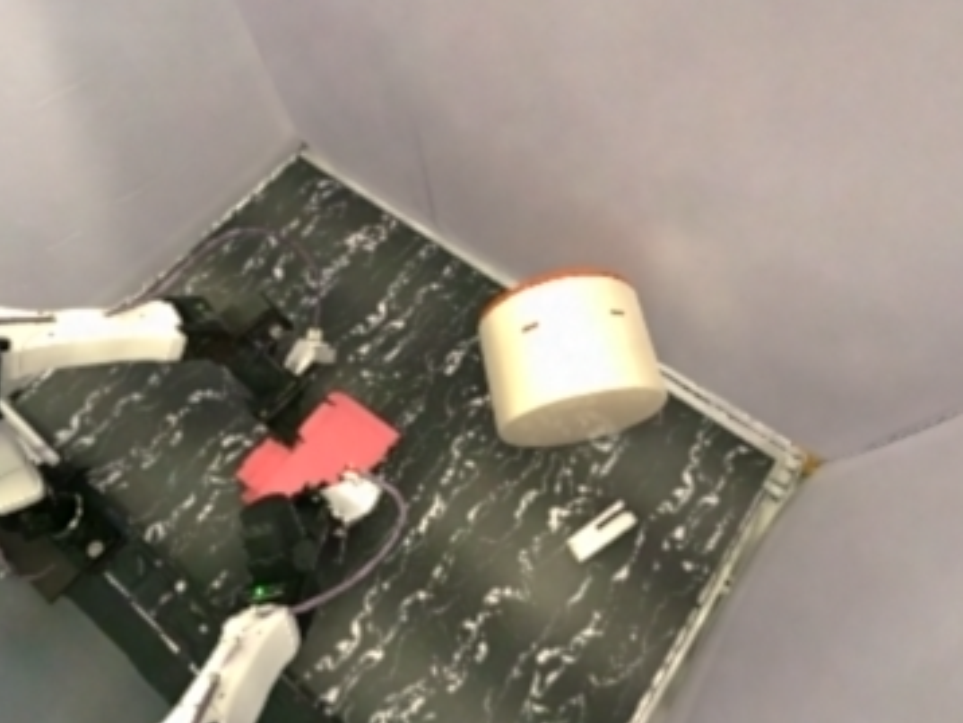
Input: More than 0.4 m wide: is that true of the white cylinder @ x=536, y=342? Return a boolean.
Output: False
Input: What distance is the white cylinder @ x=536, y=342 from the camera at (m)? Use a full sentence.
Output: The range from the camera to the white cylinder @ x=536, y=342 is 0.695 m.
